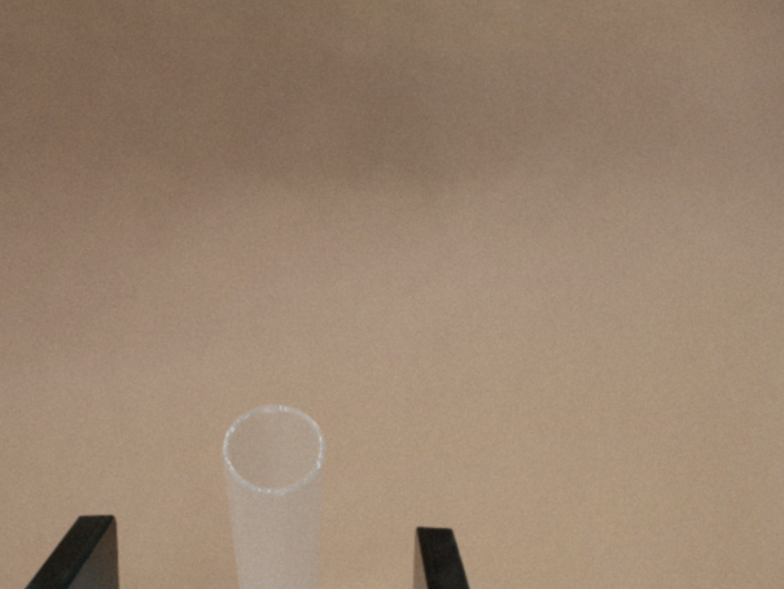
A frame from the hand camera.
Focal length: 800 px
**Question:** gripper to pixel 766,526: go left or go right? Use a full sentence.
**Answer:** To center on pixel 766,526, the arm must translate right.

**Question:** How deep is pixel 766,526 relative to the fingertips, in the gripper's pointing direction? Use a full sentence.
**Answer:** Pixel 766,526 lies ahead of the gripper tips, along the gripper axis, by 178 mm.

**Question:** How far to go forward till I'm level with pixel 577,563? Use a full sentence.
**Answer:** Looking down the gripper's axis, the fingertips are behind pixel 577,563 by 149 mm.

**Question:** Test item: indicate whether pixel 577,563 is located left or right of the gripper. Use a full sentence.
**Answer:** Relative to the gripper, pixel 577,563 is on the right.

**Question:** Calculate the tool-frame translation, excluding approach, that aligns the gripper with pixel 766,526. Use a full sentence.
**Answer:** The sideways and vertical offset from the gripper's axis to pixel 766,526 is 196 mm to the right and 80 mm down.

